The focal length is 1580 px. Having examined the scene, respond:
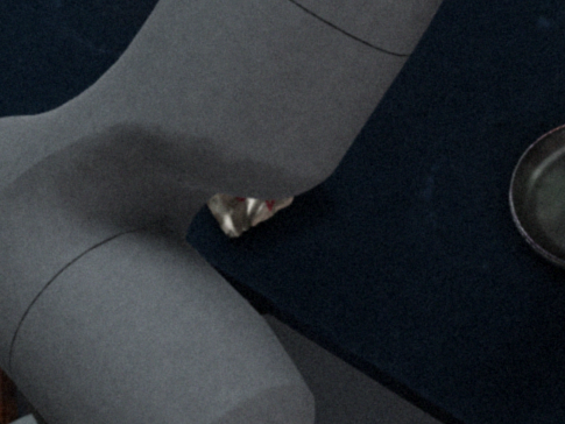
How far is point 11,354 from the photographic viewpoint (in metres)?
0.760

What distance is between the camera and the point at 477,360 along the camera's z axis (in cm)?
113.0

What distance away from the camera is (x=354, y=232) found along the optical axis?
1207 millimetres

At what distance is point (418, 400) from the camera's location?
113.1cm

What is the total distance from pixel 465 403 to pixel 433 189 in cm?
18.9

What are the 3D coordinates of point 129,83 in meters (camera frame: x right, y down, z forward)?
(-0.069, -0.058, 0.725)

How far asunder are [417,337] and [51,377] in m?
0.458

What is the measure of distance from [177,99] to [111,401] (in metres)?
0.138

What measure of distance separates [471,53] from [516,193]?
0.511 feet

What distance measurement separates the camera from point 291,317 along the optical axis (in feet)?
3.864

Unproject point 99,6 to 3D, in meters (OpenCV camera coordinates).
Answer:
(-0.155, -0.174, 1.371)

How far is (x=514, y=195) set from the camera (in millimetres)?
1189

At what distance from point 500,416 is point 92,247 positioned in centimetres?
44.5

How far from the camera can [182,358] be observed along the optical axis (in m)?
0.712

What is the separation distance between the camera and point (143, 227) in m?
0.768

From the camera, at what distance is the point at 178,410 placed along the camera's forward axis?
2.306 ft

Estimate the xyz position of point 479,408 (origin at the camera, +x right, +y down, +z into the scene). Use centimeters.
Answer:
(13.9, 13.9, 110.8)
